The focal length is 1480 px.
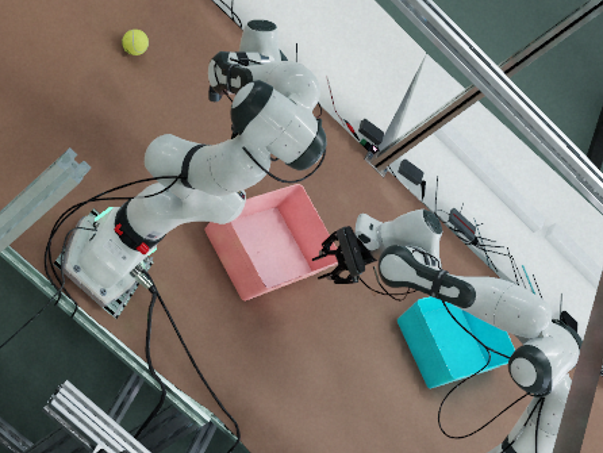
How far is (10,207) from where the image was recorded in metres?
2.01

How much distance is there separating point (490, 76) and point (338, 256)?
3.680 feet

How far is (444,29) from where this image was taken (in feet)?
8.66

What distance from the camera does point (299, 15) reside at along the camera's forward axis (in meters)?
4.49

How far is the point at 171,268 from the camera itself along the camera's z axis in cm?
363.7

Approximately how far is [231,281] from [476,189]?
47.41 inches

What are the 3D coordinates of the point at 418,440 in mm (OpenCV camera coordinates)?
(311, 568, 3931)

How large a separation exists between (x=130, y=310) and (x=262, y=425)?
432mm

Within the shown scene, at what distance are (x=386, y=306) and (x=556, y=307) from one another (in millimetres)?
796

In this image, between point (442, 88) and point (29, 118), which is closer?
point (29, 118)

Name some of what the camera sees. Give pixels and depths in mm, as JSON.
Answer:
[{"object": "long white bar", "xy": [457, 139], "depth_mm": 4675}]

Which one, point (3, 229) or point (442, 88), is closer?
point (3, 229)

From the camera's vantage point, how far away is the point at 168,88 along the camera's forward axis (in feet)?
12.92

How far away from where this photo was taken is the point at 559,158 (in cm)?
274.1

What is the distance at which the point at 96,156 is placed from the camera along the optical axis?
3.65 meters

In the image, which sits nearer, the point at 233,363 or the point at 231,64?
the point at 231,64

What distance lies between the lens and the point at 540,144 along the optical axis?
107.22 inches

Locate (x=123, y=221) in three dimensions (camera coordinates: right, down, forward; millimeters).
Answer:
(-406, -12, 3386)
